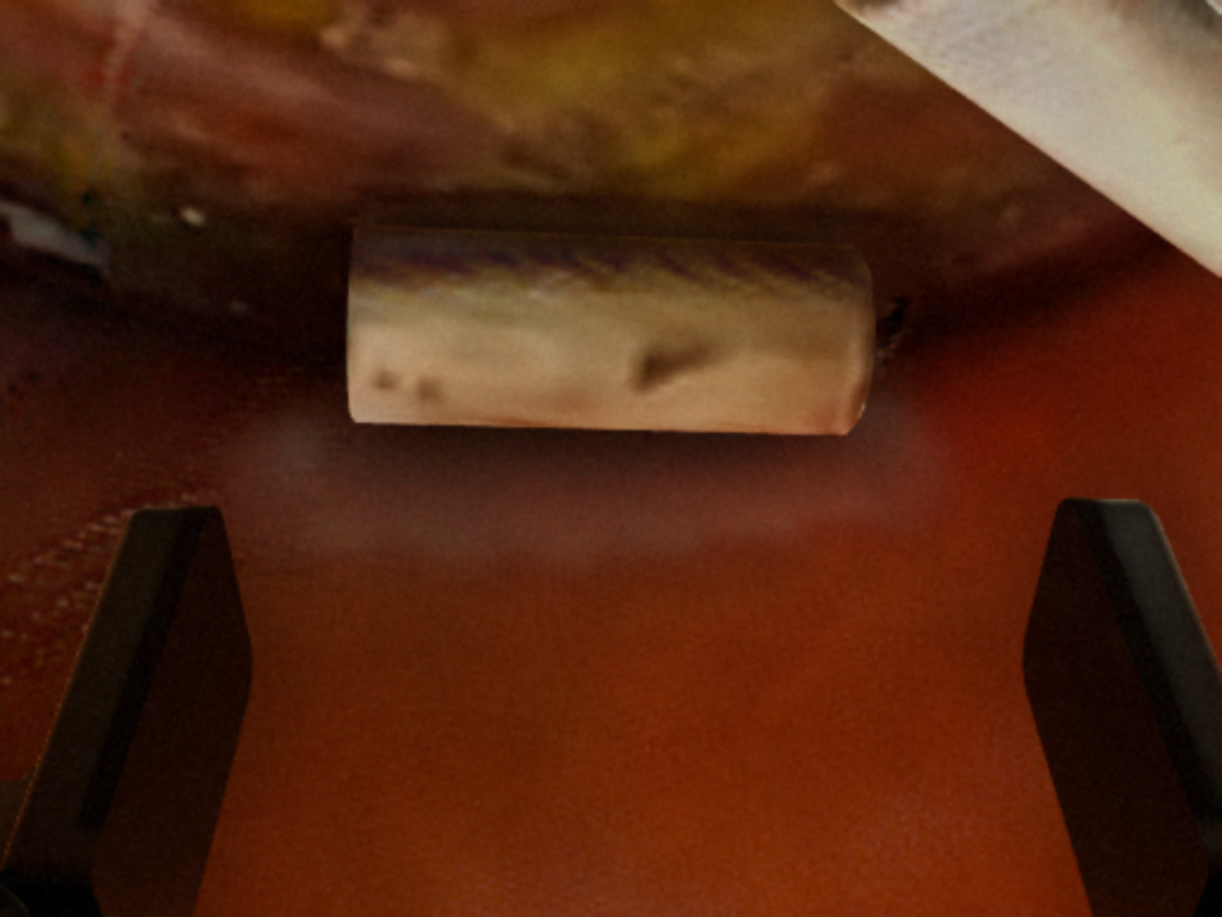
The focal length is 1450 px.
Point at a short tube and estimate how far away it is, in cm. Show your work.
Pixel: (683, 342)
Endpoints: (348, 323), (875, 341)
Apparent size = sqrt((875 - 348)^2 + (341 - 323)^2) = 527 px
Actual size ≈ 5.7 cm
Depth = focal length * actual size / apparent size = 1450 * 5.7 / 527 = 15.7 cm
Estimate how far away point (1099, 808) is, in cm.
11.1
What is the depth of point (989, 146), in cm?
15.8
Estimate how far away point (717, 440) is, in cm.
18.7
